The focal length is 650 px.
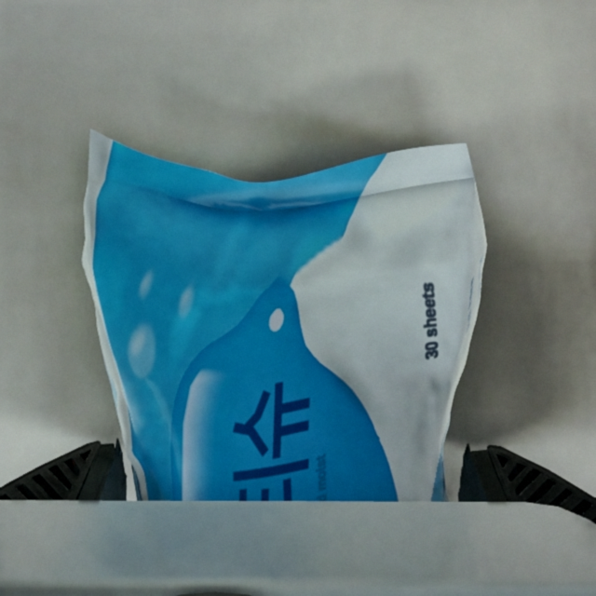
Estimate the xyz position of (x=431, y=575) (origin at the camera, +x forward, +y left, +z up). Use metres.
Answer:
(0.024, -0.005, -0.010)

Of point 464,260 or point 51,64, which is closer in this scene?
point 464,260

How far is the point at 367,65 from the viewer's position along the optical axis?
0.561 ft

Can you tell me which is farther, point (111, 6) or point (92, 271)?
point (111, 6)

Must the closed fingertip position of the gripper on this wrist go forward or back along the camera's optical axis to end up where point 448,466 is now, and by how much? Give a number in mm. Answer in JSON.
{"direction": "forward", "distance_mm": 20}

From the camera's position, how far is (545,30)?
17.0cm

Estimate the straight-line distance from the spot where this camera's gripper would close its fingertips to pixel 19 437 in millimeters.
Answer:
80

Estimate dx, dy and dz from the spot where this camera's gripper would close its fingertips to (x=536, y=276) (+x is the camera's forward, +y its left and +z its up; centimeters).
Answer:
(1.5, -6.6, 5.0)

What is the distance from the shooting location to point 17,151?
0.17 metres

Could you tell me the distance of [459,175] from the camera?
140mm

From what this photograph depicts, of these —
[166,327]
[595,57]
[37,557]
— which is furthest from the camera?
[595,57]

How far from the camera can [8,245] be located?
177mm

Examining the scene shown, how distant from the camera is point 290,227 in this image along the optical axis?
138 millimetres

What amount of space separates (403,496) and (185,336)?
2.03 inches

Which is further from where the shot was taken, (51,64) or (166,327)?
(51,64)

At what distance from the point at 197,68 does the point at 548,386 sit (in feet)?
0.42

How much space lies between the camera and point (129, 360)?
5.01 inches

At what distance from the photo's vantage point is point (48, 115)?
173mm

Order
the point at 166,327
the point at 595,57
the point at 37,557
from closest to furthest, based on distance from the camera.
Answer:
the point at 37,557 → the point at 166,327 → the point at 595,57

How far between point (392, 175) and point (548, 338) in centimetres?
7.1

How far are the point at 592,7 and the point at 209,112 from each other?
104 mm

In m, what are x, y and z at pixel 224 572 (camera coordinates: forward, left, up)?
(0.024, 0.003, -0.010)

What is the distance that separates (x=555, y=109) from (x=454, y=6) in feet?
0.12

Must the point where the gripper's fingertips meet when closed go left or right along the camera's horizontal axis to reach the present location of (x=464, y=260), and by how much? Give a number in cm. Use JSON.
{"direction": "right", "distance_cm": 3.4}

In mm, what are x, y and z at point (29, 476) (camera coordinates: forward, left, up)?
(145, 60, -40)

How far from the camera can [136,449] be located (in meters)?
0.14
